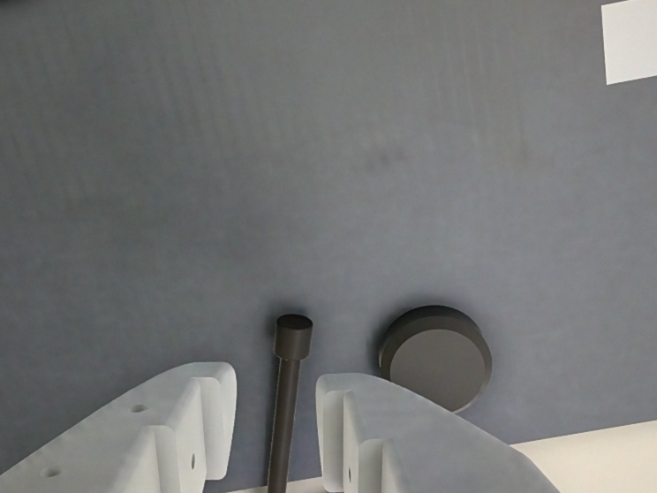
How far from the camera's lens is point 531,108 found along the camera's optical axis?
0.085 m

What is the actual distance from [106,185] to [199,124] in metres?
0.016

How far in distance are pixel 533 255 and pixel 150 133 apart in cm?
5.5

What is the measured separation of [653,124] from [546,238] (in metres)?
0.020

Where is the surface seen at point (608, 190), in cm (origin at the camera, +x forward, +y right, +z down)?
(8.8, 3.8, -0.8)

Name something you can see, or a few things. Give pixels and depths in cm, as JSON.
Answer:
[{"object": "black screw", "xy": [291, 354], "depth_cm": 9.0}]

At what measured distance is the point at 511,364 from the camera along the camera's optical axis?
3.76 inches

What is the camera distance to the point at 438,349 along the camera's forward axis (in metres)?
0.089

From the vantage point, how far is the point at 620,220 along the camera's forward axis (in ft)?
0.291

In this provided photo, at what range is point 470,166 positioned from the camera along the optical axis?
8.7cm

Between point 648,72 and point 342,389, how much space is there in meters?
0.057

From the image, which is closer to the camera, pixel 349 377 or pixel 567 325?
pixel 349 377

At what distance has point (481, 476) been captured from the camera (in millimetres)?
48

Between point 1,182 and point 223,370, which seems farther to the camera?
point 1,182

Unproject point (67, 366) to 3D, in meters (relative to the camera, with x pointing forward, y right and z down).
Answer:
(0.098, -0.039, 0.018)

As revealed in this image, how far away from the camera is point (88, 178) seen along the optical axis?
0.089 meters

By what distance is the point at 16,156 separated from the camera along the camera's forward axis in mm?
89
